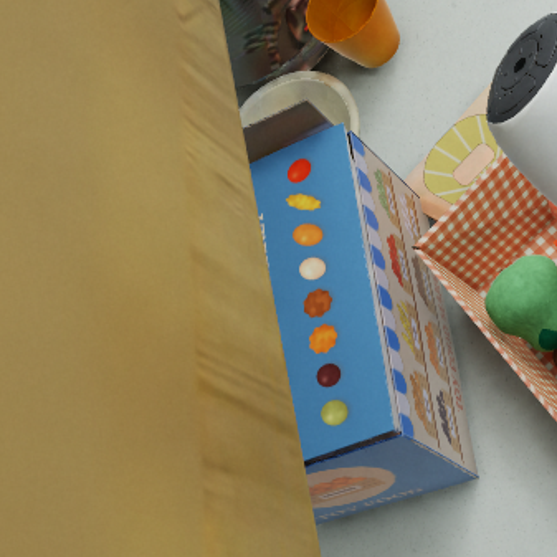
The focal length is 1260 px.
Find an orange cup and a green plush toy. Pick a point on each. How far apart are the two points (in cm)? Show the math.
Orange cup: pixel (346, 7), depth ≈ 125.8 cm
Green plush toy: pixel (551, 323), depth ≈ 103.0 cm
Gap in the image plane ≈ 37.7 cm
Depth gap = 125.8 - 103.0 = 22.8 cm
Distance = √(gap in the image plane² + depth gap²) = √(37.7² + 22.8²) = 44.1 cm
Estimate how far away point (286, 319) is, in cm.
103.0
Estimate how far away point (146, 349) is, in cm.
51.7
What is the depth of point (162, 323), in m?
0.536
